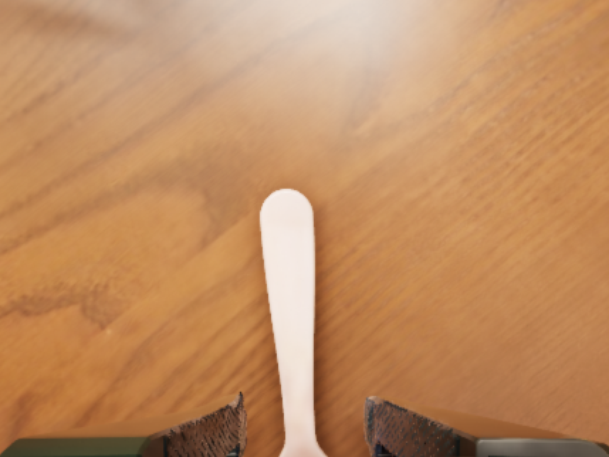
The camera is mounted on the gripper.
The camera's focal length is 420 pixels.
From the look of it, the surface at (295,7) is 17.5 centimetres from the camera.
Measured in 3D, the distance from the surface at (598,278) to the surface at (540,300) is 2.6 centimetres.
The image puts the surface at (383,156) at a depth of 17.8 centimetres.
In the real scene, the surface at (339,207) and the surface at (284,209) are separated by 2.5 centimetres, point to point.
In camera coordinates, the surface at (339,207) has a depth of 17.9 centimetres.
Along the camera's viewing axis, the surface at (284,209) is 17.1 centimetres out.
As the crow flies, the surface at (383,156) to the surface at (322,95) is 3.7 centimetres.
